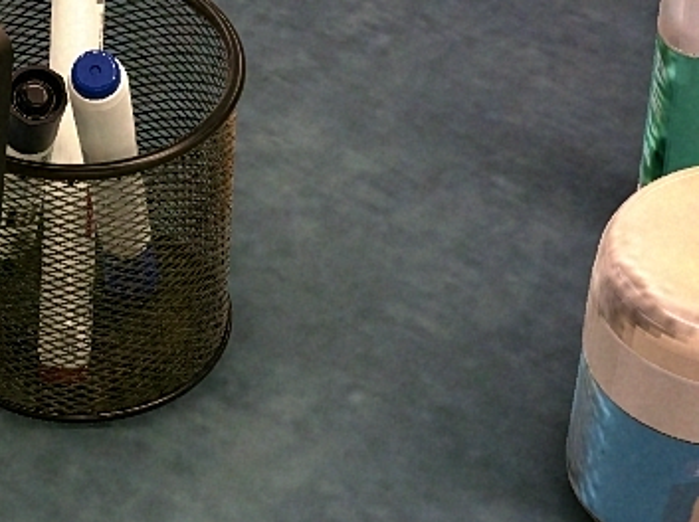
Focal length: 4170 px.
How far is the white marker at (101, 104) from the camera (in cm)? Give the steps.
True size ~ 1.5 cm
Opposite edges: (71, 109), (130, 101)
Size in the image = sqrt((130 - 71)**2 + (109 - 101)**2) = 60 px
Depth = focal length * true size / size in the image = 4170 * 1.5 / 60 = 104.2 cm
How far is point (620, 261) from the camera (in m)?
1.069
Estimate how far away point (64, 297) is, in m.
1.137
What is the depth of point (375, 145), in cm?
122.6
